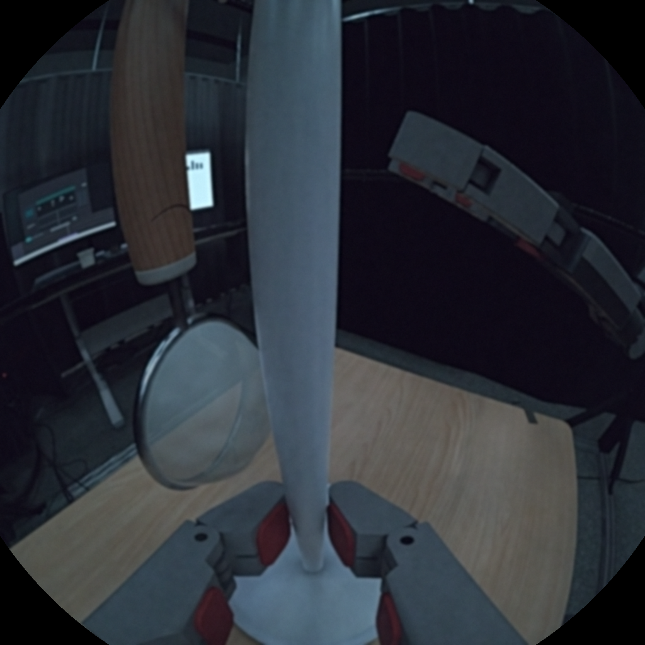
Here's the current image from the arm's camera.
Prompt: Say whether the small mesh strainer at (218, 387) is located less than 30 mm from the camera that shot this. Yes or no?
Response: no

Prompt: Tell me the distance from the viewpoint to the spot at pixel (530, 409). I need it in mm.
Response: 359 mm

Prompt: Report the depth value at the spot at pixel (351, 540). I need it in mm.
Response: 87 mm

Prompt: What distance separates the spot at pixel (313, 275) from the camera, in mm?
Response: 49 mm

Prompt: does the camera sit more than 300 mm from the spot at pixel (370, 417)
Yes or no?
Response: yes

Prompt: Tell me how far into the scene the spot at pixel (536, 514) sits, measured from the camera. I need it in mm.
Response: 198 mm

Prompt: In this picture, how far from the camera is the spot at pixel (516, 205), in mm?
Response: 131 mm

